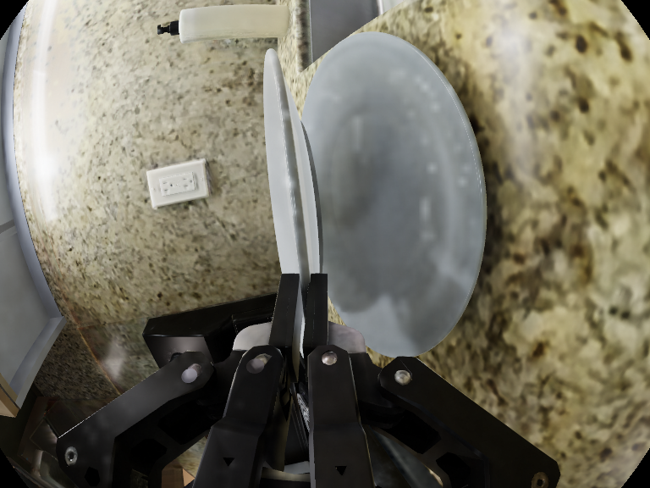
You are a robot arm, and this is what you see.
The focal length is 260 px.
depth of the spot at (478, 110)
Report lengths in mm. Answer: 106
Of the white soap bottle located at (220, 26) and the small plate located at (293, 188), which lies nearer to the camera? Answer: small plate
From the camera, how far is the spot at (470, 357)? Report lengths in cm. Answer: 14.0
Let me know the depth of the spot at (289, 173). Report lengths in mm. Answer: 87
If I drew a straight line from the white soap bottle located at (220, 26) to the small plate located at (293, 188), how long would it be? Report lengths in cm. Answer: 39.7
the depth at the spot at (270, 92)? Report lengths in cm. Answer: 18.8
